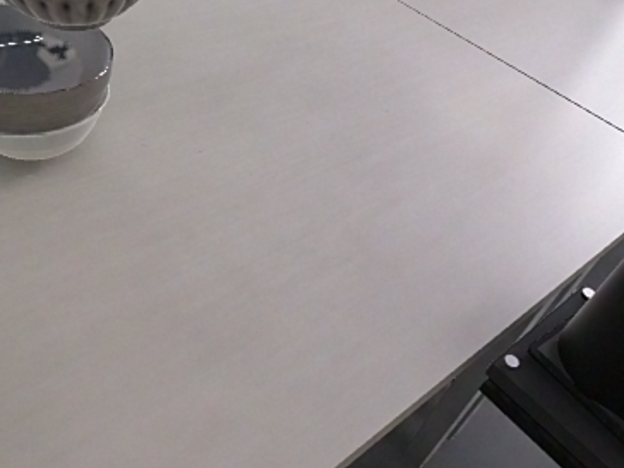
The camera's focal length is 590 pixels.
Going straight from the white bowl at (48, 141) to the surface at (196, 0) covers 0.392 m.
A straight line from the surface at (489, 456) to the surface at (259, 266) would be 0.965 m long.
From the viewpoint of this photo, the surface at (259, 266) is 0.465 m away.
Of the surface at (489, 456) and the white bowl at (48, 141), the camera is farther from the surface at (489, 456).
Seen from the camera, of the surface at (225, 307) and the surface at (196, 0) the further one is the surface at (196, 0).
The range from the camera to the surface at (319, 412) is 0.389 m.
